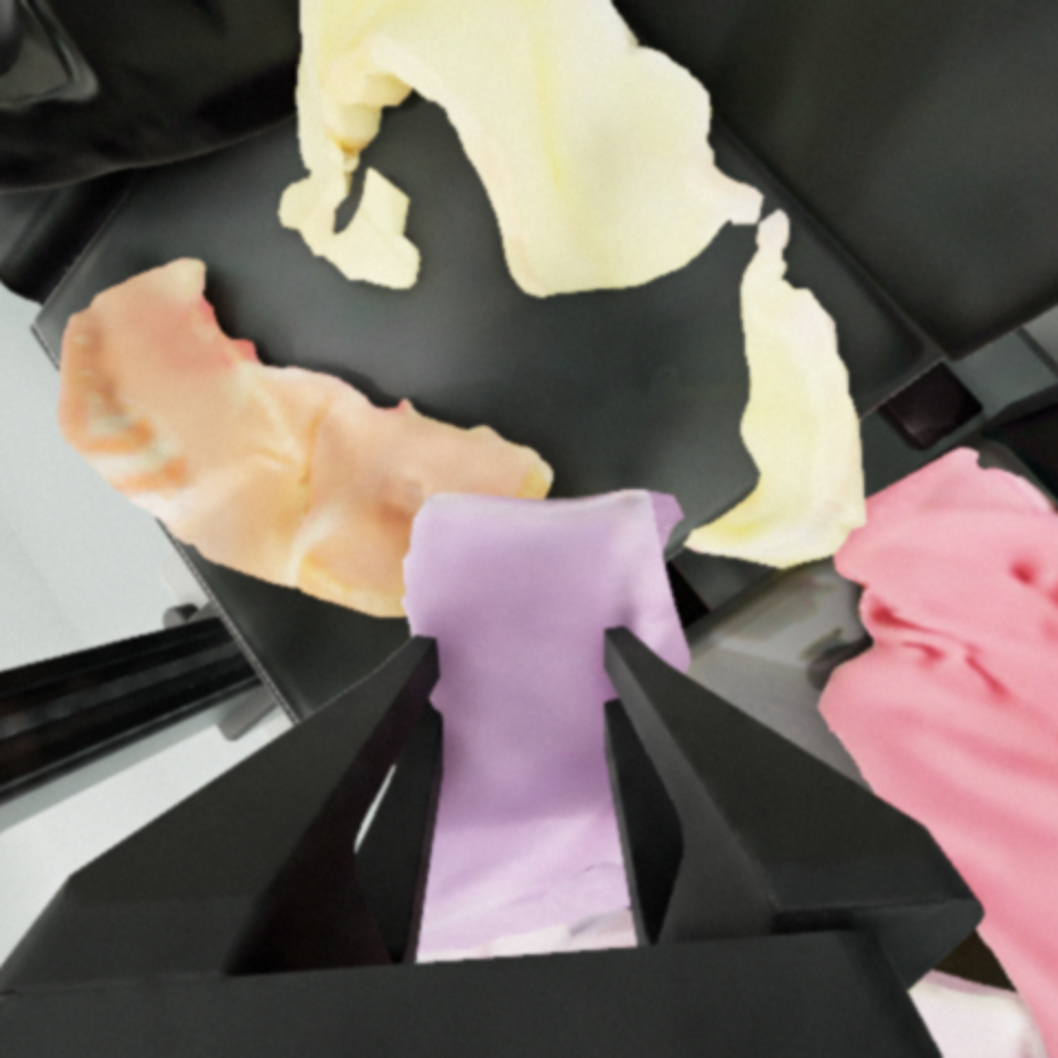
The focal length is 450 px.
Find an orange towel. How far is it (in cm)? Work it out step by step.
Pixel: (276, 457)
Edge pixels: (219, 563), (326, 374)
Apparent span = sqrt((326 - 219)^2 + (563 - 374)^2) = 217 px
Real span: about 14.9 cm
Depth = focal length * real span / apparent span = 450 * 14.9 / 217 = 30.9 cm
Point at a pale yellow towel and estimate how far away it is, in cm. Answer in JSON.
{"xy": [594, 102], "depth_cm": 23.0}
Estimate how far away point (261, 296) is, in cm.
32.5
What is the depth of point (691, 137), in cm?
24.3
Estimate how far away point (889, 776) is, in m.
0.214
